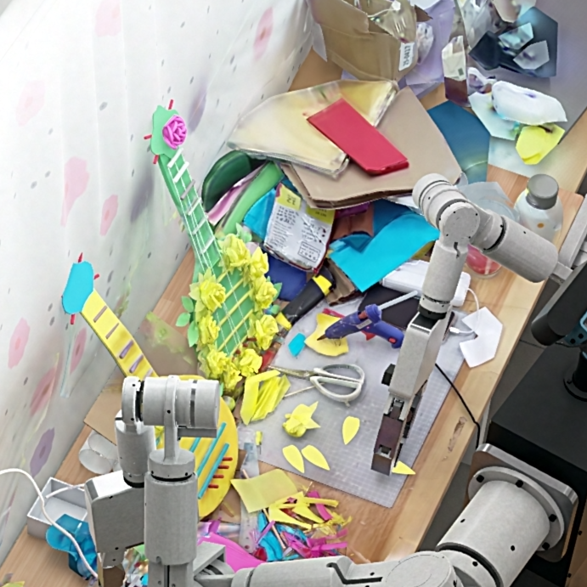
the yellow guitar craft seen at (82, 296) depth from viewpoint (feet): 13
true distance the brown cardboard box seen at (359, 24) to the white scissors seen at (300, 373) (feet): 2
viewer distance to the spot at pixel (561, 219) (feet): 15
